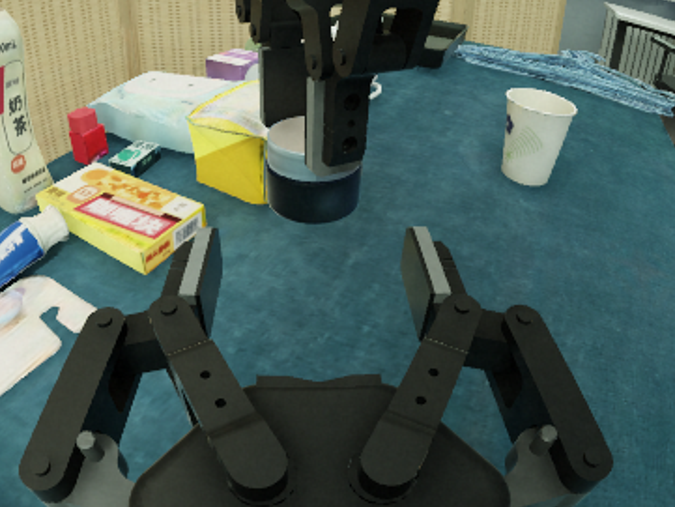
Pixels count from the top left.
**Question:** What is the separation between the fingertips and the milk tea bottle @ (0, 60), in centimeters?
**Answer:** 33.3

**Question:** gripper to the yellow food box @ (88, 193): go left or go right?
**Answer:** left

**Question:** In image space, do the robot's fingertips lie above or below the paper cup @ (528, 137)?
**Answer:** Below

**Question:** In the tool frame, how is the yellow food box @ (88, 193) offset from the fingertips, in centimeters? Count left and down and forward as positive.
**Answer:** 19.2, 10.0, 19.9

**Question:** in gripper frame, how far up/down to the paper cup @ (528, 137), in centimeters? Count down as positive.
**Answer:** 7.0

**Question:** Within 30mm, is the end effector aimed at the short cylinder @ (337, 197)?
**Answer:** Yes

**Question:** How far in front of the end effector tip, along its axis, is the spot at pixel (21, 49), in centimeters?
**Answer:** 22.7

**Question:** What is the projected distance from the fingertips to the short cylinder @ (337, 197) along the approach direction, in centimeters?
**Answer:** 2.5

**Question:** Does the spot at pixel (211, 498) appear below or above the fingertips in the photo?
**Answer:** Below

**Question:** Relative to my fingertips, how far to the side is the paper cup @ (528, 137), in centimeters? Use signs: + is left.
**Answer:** -21.8

